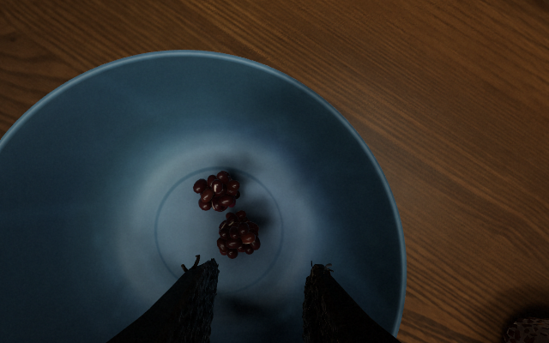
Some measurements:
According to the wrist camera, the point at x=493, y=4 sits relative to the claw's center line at 12.5 cm up.
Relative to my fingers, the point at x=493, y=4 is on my right.
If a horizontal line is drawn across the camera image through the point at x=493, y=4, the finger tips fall below it.
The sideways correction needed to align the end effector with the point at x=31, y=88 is 18.3 cm to the left.
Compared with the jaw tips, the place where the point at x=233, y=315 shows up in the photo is lower.
